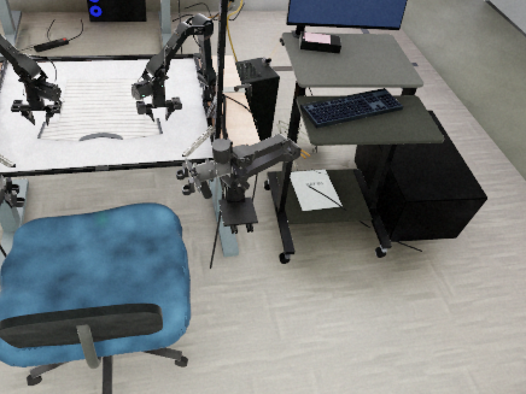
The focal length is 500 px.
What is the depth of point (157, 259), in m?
1.88
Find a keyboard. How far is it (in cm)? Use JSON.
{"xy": [372, 106], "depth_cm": 217.9}
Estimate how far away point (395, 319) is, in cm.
242.2
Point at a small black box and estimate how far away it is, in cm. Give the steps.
Location: (331, 41)
Endpoints: (299, 40), (341, 45)
Size in the image = sqrt((341 - 299)**2 + (45 - 40)**2) = 42 px
Real size ~ 19.6 cm
Depth = focal length * real size / size in the image = 500 * 19.6 / 42 = 233.3 cm
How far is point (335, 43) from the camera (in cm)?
234.1
